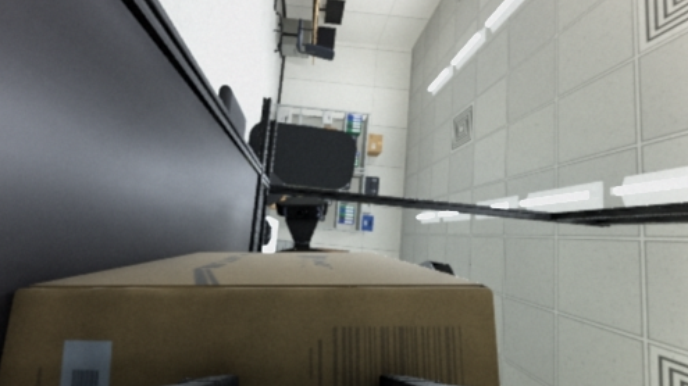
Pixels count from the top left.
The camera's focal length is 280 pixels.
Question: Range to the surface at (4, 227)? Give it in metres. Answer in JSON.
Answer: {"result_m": 0.092}

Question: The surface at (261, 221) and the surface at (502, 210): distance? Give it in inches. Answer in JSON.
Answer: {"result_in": 25.8}

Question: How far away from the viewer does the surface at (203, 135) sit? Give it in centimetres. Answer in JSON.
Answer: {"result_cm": 28.6}

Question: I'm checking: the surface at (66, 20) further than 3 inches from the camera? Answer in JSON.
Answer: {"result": true}

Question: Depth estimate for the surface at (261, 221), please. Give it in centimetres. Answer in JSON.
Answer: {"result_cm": 73.6}

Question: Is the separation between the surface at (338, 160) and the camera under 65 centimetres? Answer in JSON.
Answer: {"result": false}

